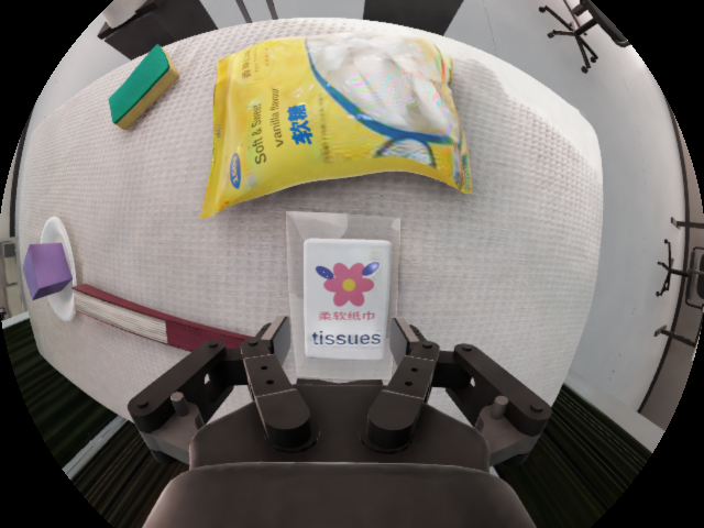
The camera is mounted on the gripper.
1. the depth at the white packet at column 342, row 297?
19.4 centimetres
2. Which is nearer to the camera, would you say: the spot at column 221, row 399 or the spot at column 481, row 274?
the spot at column 221, row 399
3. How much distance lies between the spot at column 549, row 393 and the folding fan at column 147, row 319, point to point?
54.8 centimetres
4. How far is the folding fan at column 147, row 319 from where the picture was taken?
19.7 centimetres
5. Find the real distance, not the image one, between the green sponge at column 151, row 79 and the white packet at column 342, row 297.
31.7 centimetres
